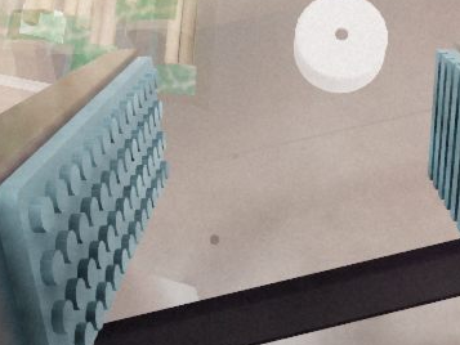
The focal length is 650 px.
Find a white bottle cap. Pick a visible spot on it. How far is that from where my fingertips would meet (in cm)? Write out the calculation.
Where the fingertips would meet: at (298, 117), depth ≈ 11.1 cm
White bottle cap: at (313, 44), depth ≈ 20.6 cm
Forward = object depth - fingertip depth = 20.6 - 11.1 = 9.5 cm
Right of the fingertips ≈ 0.4 cm
Down from the fingertips ≈ -3.9 cm
Total distance = sqrt(forward^2 + right^2 + down^2) = sqrt(9.5^2 + 0.4^2 + (-3.9)^2) = 10.3 cm
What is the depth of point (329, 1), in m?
0.208
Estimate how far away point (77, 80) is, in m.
0.085
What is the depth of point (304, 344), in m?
0.981
